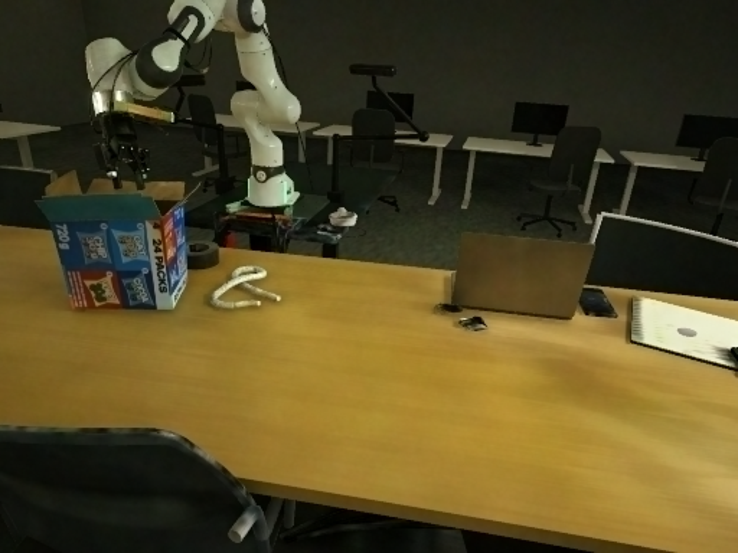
<question>camera to the white rope at pixel x=241, y=280 distance pls
In centimetres, please. Round it. Just the number.</question>
<answer>136</answer>
<question>Distance of the open snack box at pixel x=123, y=259 from the lens in centimetres? Round it. Just the number.</question>
<answer>118</answer>
<question>Which has the lower depth value, the open laptop at pixel x=551, y=268 or point x=149, y=498?</question>
<answer>point x=149, y=498</answer>
<question>Please report the distance between the lens and point x=381, y=342. In centimetres, please. Round it. Just the number.</question>
<answer>115</answer>
<question>How far is point x=448, y=329 from where the picture was taken in centimetres? Round it. Just the number.</question>
<answer>123</answer>
